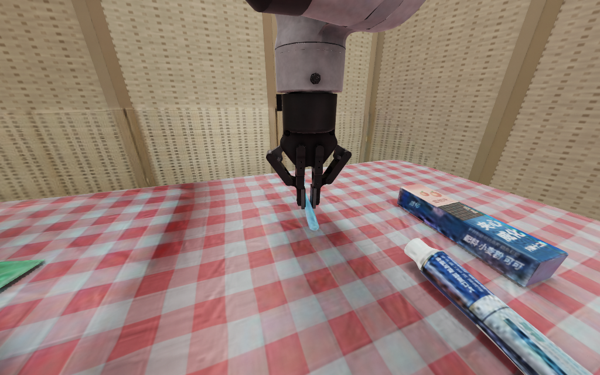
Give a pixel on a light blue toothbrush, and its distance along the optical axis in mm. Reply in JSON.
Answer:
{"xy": [313, 221], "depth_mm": 285}

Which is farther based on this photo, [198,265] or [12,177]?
[12,177]

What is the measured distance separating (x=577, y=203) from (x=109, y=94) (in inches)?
56.62

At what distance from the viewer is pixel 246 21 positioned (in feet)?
2.209

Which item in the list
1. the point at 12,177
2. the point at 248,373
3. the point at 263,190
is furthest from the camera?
the point at 12,177

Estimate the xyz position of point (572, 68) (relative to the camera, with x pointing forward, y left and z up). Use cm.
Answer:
(53.6, -73.4, 32.1)

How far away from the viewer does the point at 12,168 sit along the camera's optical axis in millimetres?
613

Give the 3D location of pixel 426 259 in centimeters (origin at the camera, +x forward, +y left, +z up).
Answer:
(22.5, -14.3, -8.2)

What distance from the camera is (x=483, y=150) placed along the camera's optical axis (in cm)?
71.4

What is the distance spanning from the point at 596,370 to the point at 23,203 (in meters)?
0.844

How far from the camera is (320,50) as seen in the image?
0.214 meters

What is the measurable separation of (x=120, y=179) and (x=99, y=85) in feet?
0.991

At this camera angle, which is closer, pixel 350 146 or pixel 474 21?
pixel 474 21

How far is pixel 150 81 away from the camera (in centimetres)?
63.8

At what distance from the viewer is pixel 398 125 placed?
3.049 feet

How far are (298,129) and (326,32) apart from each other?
10.4 centimetres

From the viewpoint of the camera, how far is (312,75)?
0.714ft

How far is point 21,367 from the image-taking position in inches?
6.19
